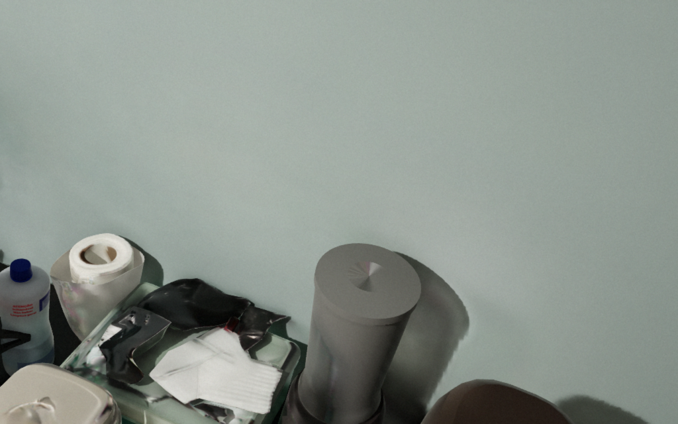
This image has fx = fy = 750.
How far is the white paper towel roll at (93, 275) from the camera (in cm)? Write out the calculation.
True size ≈ 15.7 cm
Endpoints: (62, 308), (127, 241)
Size in pixels = sqrt((127 - 62)^2 + (308 - 241)^2) = 93 px
Depth = focal length * true size / size in pixels = 750 * 15.7 / 93 = 126.6 cm
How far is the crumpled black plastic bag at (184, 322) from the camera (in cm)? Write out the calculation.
True size ≈ 25.9 cm
Endpoints: (99, 348), (249, 304)
Size in pixels = sqrt((249 - 99)^2 + (348 - 304)^2) = 156 px
Depth = focal length * true size / size in pixels = 750 * 25.9 / 156 = 124.5 cm
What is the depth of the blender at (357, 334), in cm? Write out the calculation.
True size ≈ 12.9 cm
Endpoints: (310, 328), (399, 341)
Size in pixels = sqrt((399 - 310)^2 + (341 - 328)^2) = 90 px
Depth = focal length * true size / size in pixels = 750 * 12.9 / 90 = 107.5 cm
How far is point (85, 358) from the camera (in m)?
1.19
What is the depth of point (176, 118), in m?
1.16
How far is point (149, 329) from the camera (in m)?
1.20
